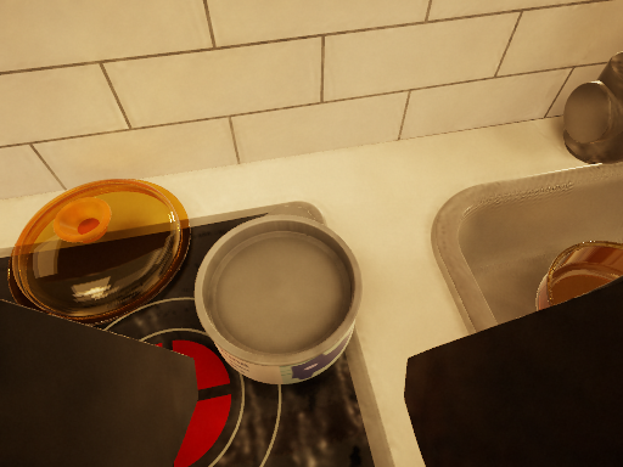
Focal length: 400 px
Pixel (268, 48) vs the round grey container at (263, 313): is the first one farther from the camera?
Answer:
Yes.
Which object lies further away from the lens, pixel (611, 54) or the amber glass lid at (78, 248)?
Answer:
Pixel (611, 54).
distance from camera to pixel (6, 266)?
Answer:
Around 19.5 centimeters.
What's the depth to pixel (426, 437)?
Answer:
Around 7.8 centimeters.
